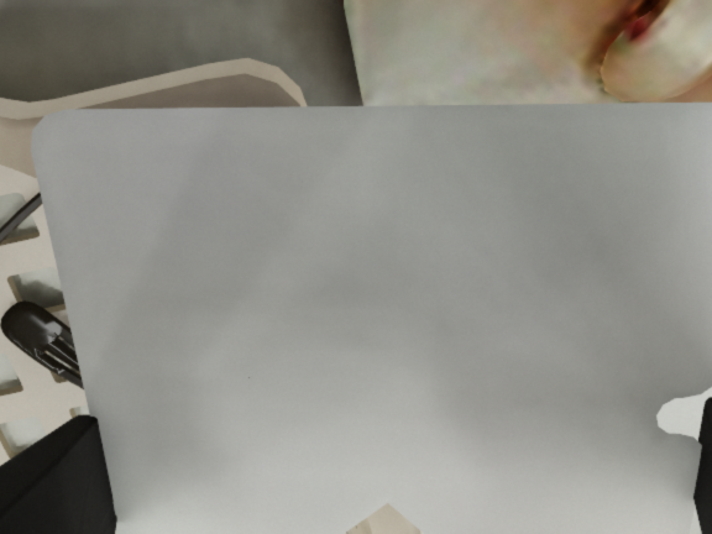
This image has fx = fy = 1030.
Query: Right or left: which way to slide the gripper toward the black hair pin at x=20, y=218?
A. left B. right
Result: A
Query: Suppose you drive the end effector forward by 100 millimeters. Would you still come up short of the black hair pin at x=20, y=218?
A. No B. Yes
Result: A
